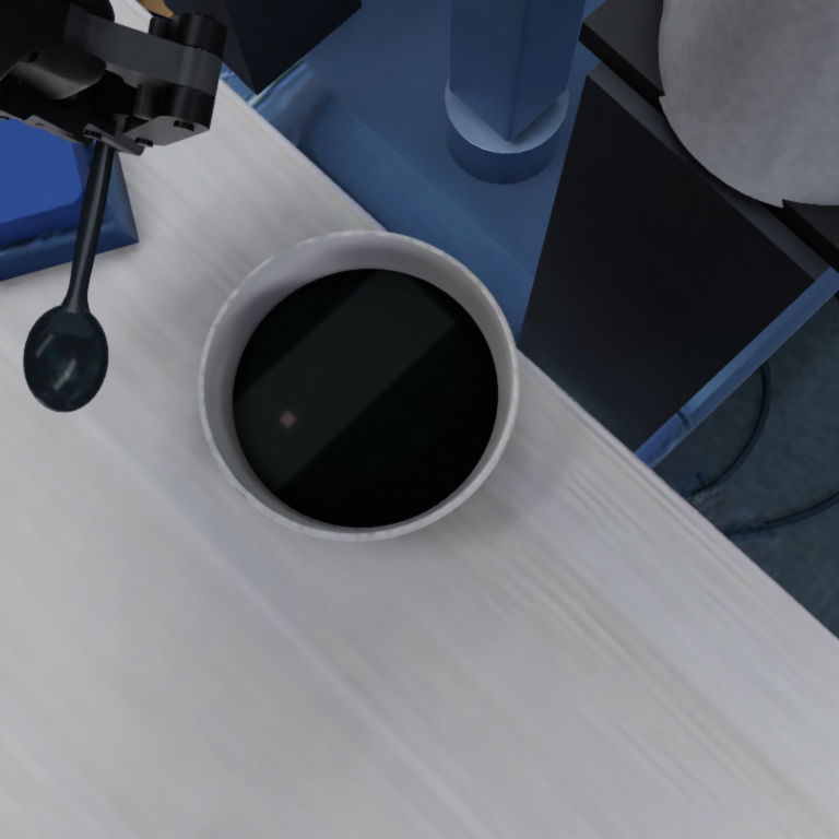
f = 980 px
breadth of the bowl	120 millimeters
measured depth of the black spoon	334 millimeters
